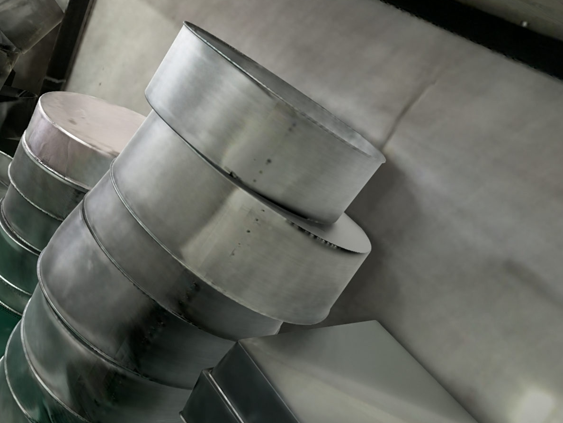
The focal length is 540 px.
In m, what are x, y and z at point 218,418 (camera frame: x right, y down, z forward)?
(-0.052, 0.172, 0.453)

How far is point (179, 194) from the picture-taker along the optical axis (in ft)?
1.592

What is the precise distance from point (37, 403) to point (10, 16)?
2.706 ft

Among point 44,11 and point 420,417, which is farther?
point 44,11

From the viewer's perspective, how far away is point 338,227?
57.5 cm

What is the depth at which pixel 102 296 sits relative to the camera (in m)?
0.525

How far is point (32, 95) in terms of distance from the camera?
1.229 meters

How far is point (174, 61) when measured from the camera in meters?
0.505

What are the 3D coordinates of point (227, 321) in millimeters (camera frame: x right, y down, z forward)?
(-53, 108, 532)

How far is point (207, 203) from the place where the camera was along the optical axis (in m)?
0.476

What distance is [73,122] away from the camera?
2.395ft

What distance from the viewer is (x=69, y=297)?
53.9 centimetres

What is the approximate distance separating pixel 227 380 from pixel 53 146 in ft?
1.357

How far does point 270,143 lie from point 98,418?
0.324 metres

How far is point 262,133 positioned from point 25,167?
41.5cm

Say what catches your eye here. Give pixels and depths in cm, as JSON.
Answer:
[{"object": "pan", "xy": [298, 131], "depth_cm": 46.2}]

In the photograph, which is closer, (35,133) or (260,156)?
(260,156)

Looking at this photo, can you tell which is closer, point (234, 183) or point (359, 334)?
point (234, 183)
